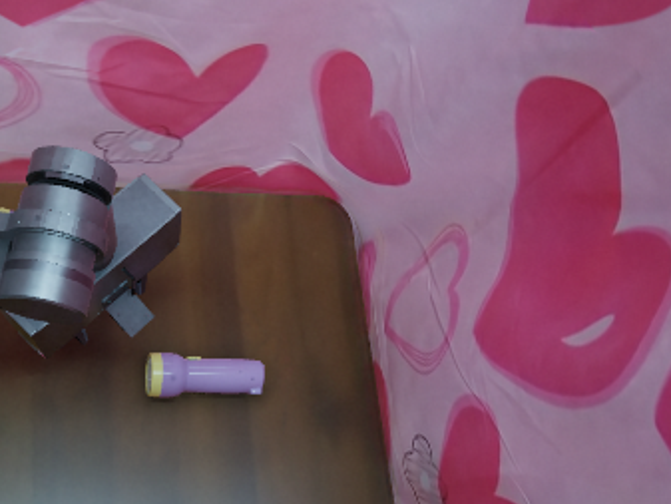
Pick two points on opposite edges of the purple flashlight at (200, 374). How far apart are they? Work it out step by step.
True span ≈ 12.1 cm
Edges: (145, 374), (264, 374)
Apparent span = 264 - 145 = 119 px
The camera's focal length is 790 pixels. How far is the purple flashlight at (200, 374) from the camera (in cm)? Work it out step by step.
Distance = focal length · true span / apparent span = 790 · 12.1 / 119 = 80.3 cm
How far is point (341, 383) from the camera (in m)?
0.893
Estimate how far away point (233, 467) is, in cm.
81.9
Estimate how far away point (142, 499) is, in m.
0.778
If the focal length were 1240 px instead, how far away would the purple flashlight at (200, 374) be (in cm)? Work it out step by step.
Distance = focal length · true span / apparent span = 1240 · 12.1 / 119 = 126.1 cm
